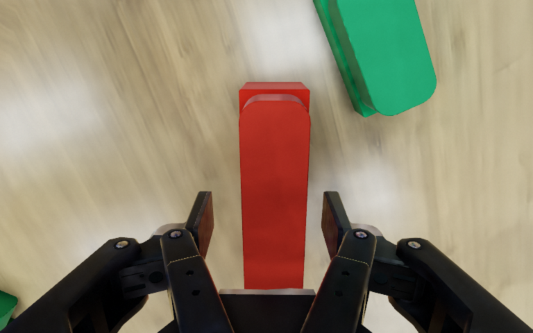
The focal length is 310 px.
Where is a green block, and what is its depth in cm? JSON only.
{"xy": [388, 30], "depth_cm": 12.7}
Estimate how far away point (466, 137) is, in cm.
18.2
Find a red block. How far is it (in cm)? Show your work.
Location: (277, 202)
Edge pixels: (240, 185), (307, 185)
Size in the image = 307 - 240 = 67 px
True size ≈ 2.8 cm
Distance = focal length · true size / size in the image = 310 · 2.8 / 67 = 13.0 cm
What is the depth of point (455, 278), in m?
0.10
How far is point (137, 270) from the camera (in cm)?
11.4
